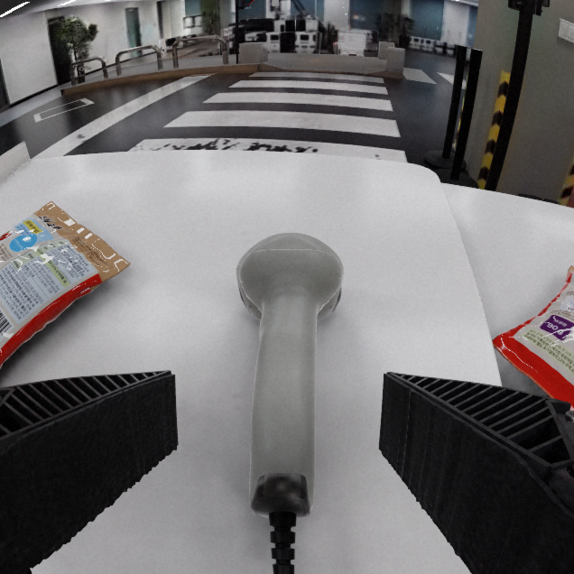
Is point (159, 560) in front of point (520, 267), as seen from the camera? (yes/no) Yes.
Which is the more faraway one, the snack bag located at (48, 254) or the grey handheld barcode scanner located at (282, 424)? The snack bag.
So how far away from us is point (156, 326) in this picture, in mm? 249 mm.
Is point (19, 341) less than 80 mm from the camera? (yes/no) No.
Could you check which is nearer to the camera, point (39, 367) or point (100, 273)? Point (39, 367).
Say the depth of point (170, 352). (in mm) 231 mm.
